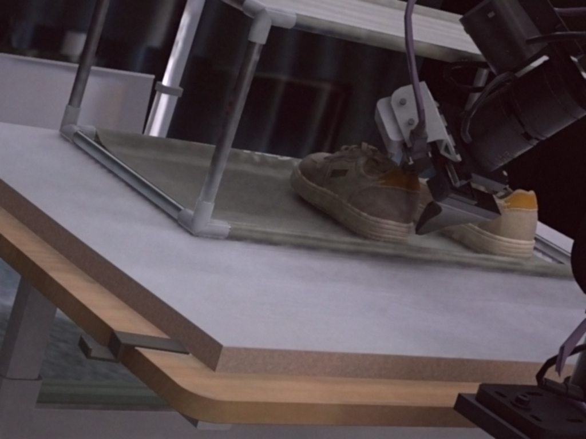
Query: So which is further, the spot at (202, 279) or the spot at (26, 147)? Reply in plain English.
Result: The spot at (26, 147) is deeper.
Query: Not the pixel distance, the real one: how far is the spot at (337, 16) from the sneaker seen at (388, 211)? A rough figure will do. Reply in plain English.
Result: I'd say 18 centimeters.
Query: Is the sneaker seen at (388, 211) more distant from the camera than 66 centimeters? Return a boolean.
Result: True
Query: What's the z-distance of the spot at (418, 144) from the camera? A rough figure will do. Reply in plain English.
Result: Somewhere near 139 centimeters.
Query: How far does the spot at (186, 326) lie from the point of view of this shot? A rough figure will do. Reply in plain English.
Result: 117 centimeters.
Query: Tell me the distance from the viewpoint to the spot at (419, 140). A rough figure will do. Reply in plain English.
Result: The depth is 138 centimeters.
